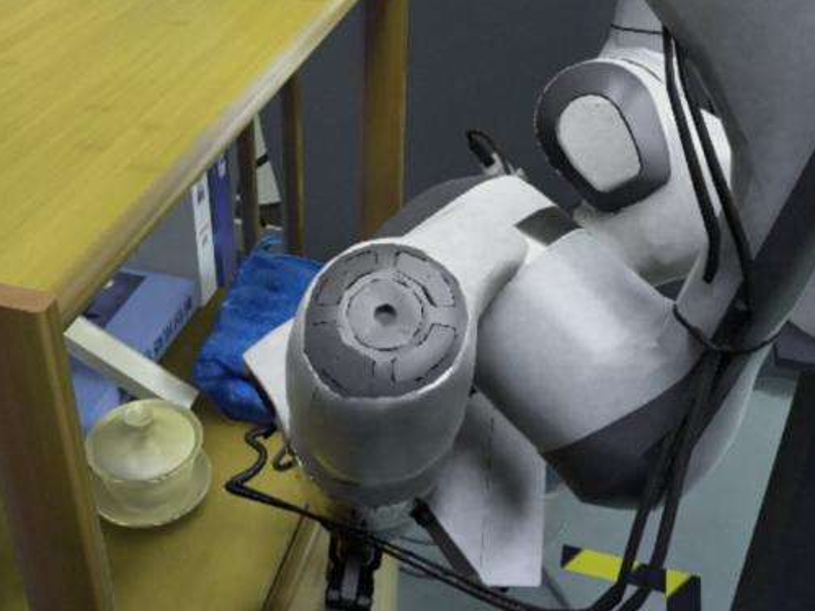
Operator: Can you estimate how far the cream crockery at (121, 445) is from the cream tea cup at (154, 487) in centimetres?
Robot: 4.1 centimeters.
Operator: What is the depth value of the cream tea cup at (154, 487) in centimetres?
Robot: 73.1 centimeters.
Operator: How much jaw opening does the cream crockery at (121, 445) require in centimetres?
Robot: 7.9 centimeters.
